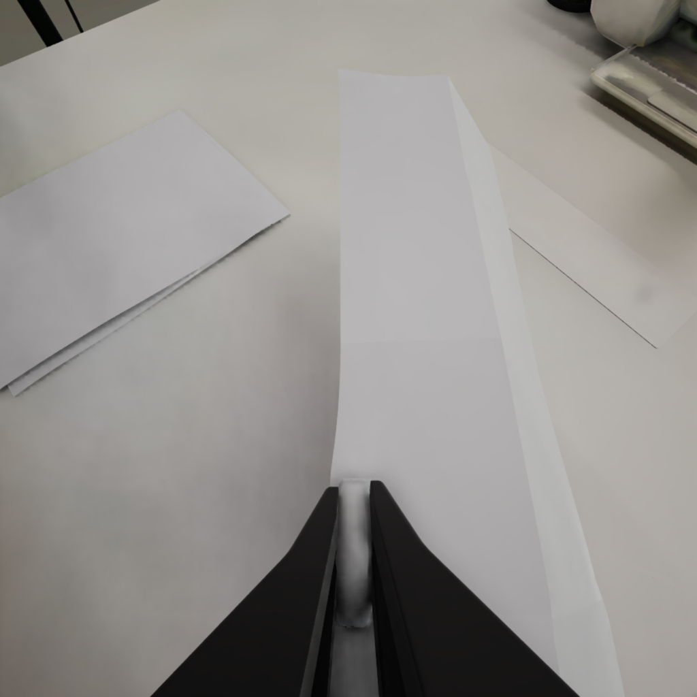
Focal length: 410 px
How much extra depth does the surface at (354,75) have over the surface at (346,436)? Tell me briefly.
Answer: Close to 2.9 inches.
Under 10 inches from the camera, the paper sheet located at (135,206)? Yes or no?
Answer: no
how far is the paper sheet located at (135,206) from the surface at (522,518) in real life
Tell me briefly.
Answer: About 17.9 inches.
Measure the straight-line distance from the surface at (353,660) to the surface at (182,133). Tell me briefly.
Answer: roughly 20.6 inches
